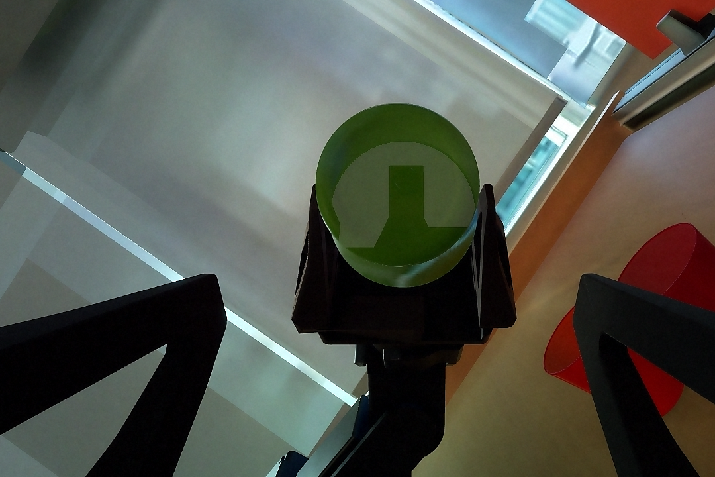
The TCP reaches the surface at <379, 373> after a tool-frame translation of 24 millimetres left, 176 millimetres down and 156 millimetres forward.
In the eye-in-hand camera, the up/down gap between the gripper's aim and the green plastic cup at <402, 181> is 10 millimetres up.
To point right at the surface at <324, 455>, the image-frame shift for the gripper is down.
Relative to the end effector, the surface at <324, 455> falls on the left.
The approach depth from the fingertips to the green plastic cup at <402, 181> is about 53 millimetres.
To be in line with the surface at <329, 286>, the fingertips should slide 43 millimetres left.
From where the picture was taken, the surface at <329, 286> is about 237 millimetres away.
